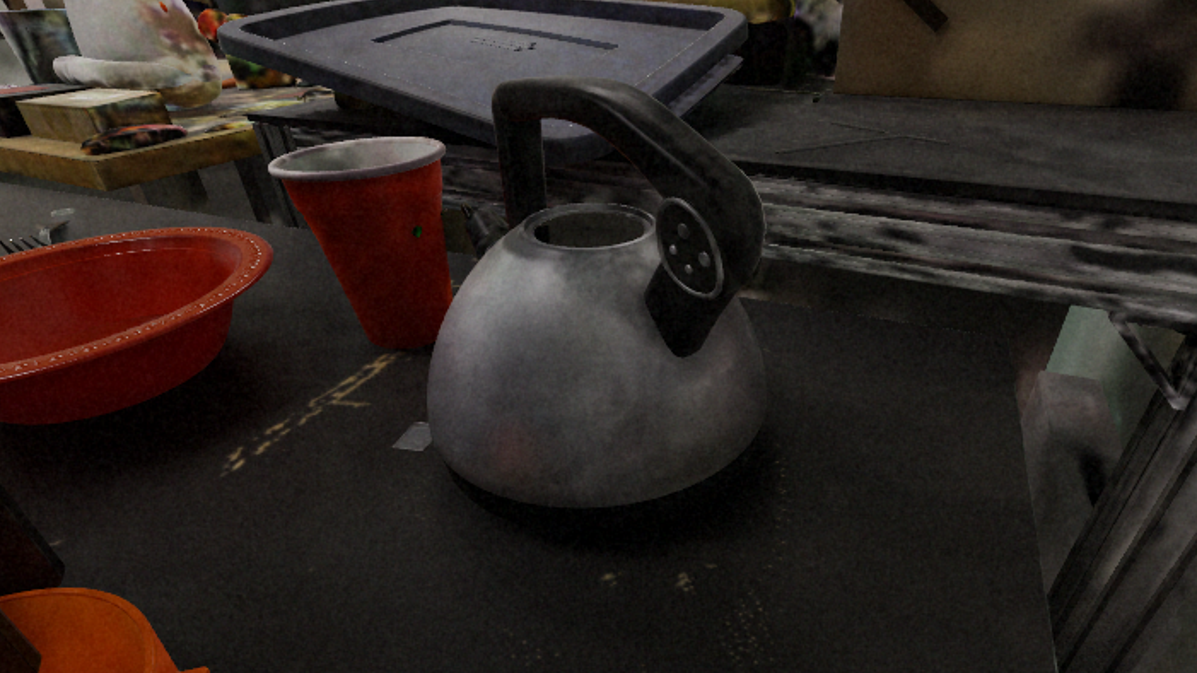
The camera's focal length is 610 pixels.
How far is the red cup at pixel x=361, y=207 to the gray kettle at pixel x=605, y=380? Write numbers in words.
seventeen centimetres

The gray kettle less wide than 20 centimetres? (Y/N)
Y

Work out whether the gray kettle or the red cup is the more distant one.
the red cup

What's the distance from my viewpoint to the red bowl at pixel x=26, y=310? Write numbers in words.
thirty-two centimetres

